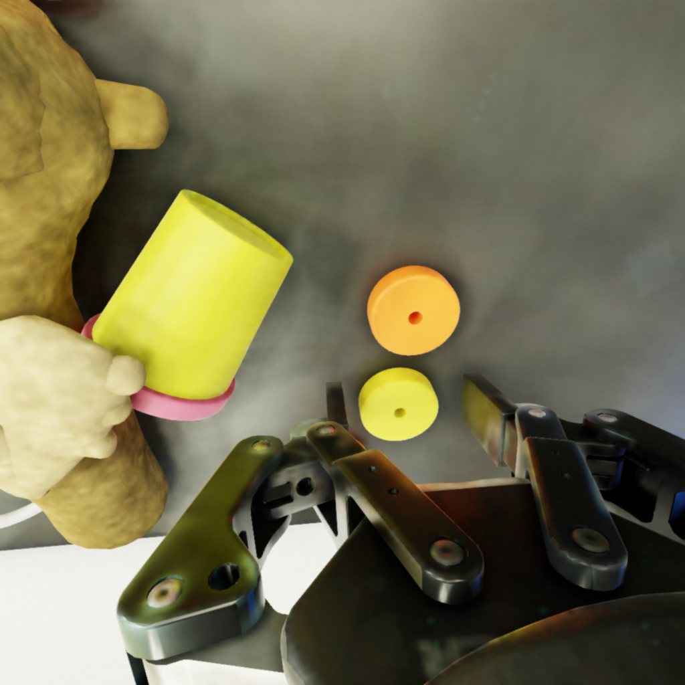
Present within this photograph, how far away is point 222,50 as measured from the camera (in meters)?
0.11

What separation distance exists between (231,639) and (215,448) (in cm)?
12.8

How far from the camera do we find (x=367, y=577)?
73 millimetres

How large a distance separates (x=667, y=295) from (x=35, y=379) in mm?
218

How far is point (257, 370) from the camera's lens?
0.558 ft

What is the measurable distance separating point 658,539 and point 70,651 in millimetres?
211

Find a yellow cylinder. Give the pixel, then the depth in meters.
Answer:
(178, 291), 0.107 meters

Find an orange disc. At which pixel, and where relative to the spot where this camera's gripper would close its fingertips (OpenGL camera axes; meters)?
[401,297], offset (-0.004, 0.039, 0.027)

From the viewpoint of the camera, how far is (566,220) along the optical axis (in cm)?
14.6

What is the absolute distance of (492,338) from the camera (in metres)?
0.17

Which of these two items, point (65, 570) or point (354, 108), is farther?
point (65, 570)

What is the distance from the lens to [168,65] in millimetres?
115

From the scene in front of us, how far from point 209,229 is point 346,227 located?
0.175 feet

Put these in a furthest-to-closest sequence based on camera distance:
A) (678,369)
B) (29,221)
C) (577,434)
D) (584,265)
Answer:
(678,369) → (584,265) → (577,434) → (29,221)

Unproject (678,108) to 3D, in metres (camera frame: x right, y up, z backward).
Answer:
(0.109, 0.076, -0.130)

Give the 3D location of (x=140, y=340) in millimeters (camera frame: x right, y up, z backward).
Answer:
(-55, 0, -110)

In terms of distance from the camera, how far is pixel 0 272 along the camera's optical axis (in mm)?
97

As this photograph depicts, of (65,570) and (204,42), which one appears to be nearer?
(204,42)

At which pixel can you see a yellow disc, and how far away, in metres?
[413, 403], 0.171 metres

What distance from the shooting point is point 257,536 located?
0.365 feet
